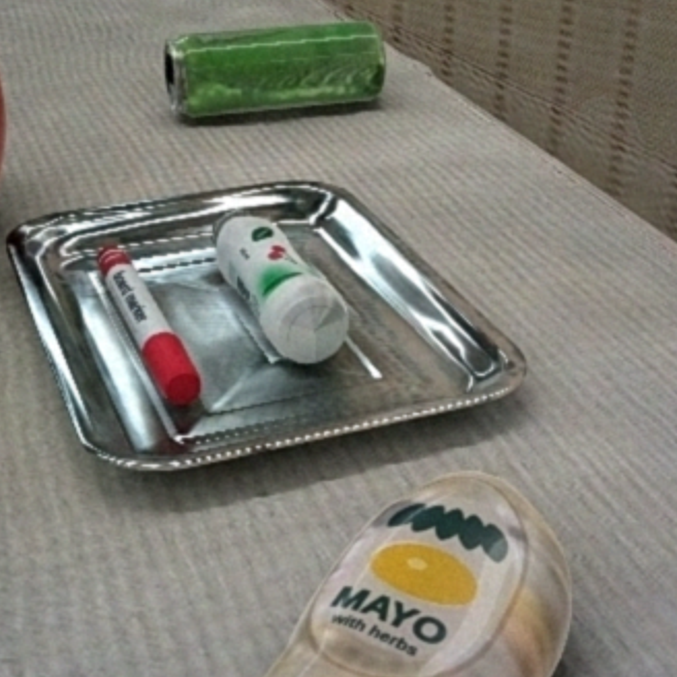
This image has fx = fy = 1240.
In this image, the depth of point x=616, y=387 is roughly 531 millimeters.
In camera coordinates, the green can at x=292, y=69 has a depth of 844 millimeters.
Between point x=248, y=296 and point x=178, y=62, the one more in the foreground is point x=248, y=296.
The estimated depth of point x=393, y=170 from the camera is 760 millimeters.
